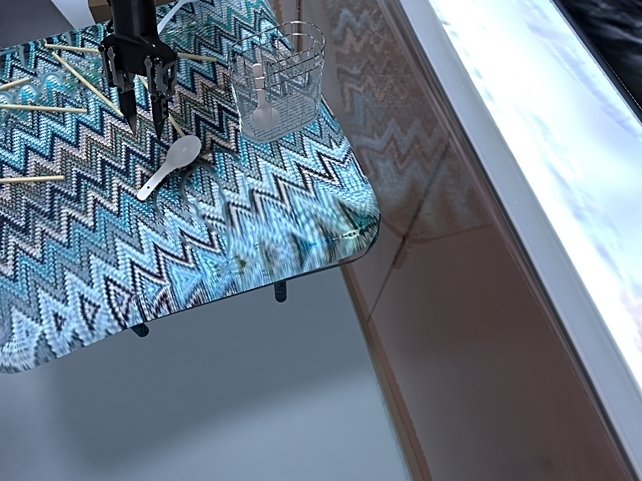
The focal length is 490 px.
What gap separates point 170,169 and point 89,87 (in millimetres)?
232

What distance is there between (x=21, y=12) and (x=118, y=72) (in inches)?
34.82

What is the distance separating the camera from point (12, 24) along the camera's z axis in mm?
1219

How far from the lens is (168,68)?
60.7 centimetres

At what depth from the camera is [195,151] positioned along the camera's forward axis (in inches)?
30.77

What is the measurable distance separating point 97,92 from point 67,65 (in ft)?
0.279

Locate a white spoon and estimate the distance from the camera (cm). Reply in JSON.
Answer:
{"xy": [185, 155], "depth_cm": 78.1}

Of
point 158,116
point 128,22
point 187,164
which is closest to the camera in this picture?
point 128,22

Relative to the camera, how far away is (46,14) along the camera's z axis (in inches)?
48.83

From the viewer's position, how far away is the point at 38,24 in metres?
1.224

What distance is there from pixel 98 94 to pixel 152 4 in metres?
0.316

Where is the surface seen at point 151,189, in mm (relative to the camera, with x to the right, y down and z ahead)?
(-256, -77, 744)

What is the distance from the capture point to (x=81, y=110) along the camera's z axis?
807 mm

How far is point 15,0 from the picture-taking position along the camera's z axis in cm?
125.7

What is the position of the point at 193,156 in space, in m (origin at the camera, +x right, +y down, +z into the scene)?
(-0.202, -0.133, 0.778)

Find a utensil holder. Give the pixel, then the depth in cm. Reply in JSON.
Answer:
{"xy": [308, 88], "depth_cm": 74.1}

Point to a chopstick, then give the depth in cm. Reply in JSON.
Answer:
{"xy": [62, 110], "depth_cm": 80.6}

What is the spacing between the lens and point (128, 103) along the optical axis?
641 millimetres

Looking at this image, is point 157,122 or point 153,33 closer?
point 153,33

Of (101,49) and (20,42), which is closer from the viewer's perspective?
(101,49)
